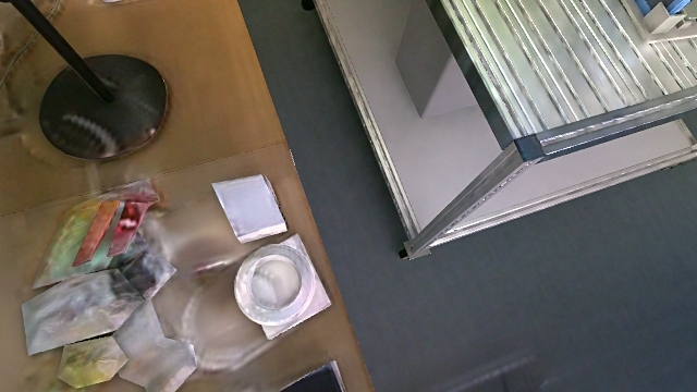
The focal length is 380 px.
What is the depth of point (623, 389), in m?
1.289
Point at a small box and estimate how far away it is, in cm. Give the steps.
Position in the image: (242, 208)
Opposite edges: (238, 178), (264, 237)
Size in pixels = √((264 − 238)² + (237 − 178)²) = 64 px
Real size ≈ 9.6 cm
Distance from the camera = focal length × real size ÷ size in pixels = 380 × 9.6 ÷ 64 = 57.0 cm
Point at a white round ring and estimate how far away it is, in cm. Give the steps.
Position in the image: (279, 305)
Opposite edges: (258, 248), (294, 325)
Size in pixels = √((294 − 258)² + (325 − 248)²) = 85 px
Real size ≈ 12.0 cm
Distance from the camera = focal length × real size ÷ size in pixels = 380 × 12.0 ÷ 85 = 53.6 cm
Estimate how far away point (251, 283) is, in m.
0.553
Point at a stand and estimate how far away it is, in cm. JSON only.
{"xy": [75, 111], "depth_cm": 61.4}
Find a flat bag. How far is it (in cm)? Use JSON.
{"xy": [151, 351], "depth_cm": 51.8}
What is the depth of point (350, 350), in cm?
55.0
